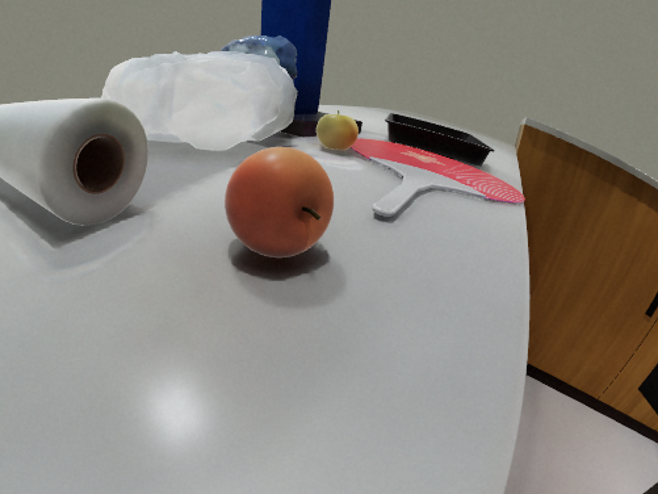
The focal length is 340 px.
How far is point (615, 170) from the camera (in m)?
0.68
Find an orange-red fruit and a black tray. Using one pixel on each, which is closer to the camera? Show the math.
Orange-red fruit: at (286, 195), depth ≈ 12.2 cm
Black tray: at (407, 137), depth ≈ 46.8 cm
Comparison: 12.2 < 46.8
Answer: orange-red fruit
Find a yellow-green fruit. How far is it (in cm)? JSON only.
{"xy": [342, 130], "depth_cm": 33.5}
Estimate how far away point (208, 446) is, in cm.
7.5
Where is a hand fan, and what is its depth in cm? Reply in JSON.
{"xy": [476, 184], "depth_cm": 32.2}
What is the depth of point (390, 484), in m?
0.07
